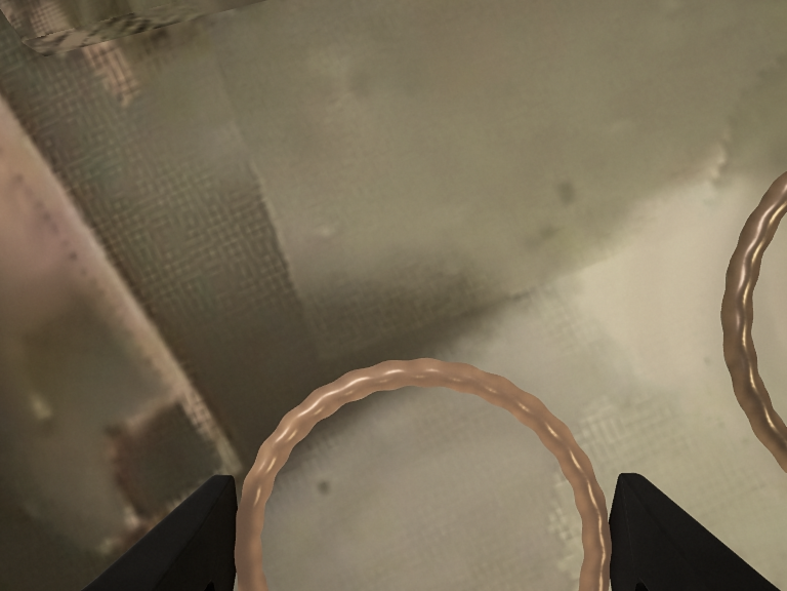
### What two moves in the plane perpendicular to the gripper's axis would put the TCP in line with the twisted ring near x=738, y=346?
45 millimetres to the right / 22 millimetres up.

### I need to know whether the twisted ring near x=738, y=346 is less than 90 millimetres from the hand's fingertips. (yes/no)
Yes.

